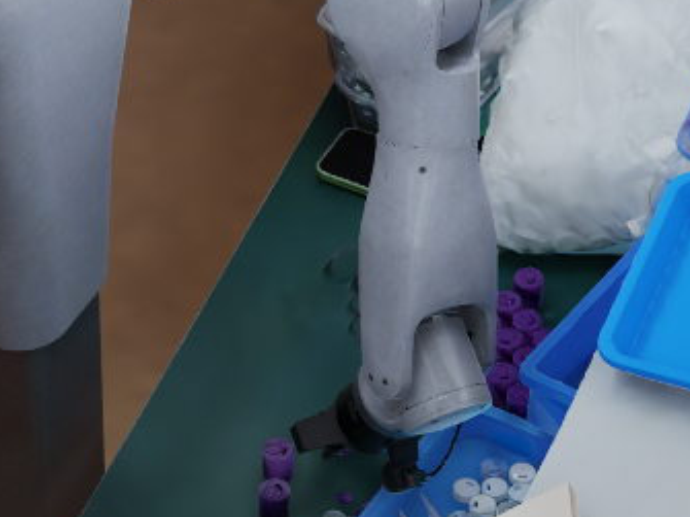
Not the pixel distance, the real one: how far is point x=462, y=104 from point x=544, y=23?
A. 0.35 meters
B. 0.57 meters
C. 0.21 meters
B.
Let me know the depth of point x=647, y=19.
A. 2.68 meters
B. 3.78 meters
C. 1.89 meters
B.
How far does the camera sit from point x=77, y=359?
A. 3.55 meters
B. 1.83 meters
A.
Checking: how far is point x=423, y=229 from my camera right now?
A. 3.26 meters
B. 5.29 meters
A.
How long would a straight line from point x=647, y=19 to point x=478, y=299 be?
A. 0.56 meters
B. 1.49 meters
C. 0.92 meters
A.
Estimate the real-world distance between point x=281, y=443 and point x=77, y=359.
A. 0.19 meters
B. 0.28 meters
A.
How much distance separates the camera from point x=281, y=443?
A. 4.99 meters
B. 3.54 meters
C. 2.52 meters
B.
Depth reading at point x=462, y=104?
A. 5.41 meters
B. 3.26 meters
B.
